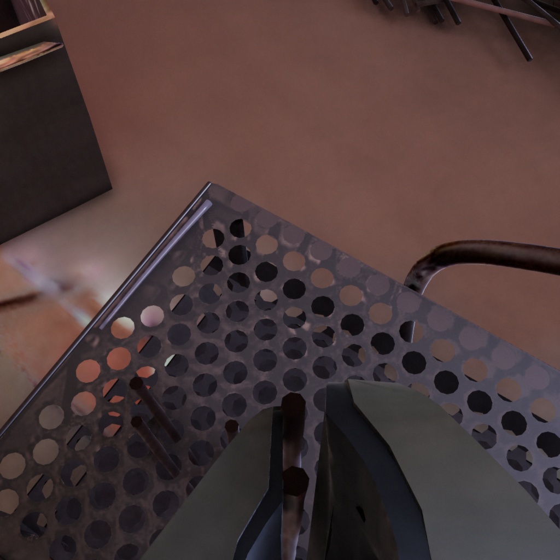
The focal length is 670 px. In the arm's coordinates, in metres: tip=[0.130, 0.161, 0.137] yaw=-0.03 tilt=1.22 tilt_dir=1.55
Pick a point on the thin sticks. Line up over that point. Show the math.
Thin sticks: pixel (497, 9)
Going straight down, the gripper lands at: (290, 507)
Error right in the picture ≈ 0.117 m
Error up in the picture ≈ 0.274 m
Picture right, in the arm's axes = (cos(yaw), sin(yaw)) = (cos(-0.03), sin(-0.03)) = (1.000, -0.030)
Picture up, in the arm's axes = (-sin(yaw), cos(yaw)) = (0.030, 1.000)
Move = error right × picture right + error up × picture up = 0.117 × (1.000, -0.030) + 0.274 × (0.030, 1.000) = (0.125, 0.270) m
Goal = tip + move = (0.130, 0.161) + (0.125, 0.270) = (0.255, 0.431) m
Length of the move = √(0.125² + 0.270²) = 0.298 m
Lined up already (within 0.02 m)? 0.298 ≥ 0.02, so no
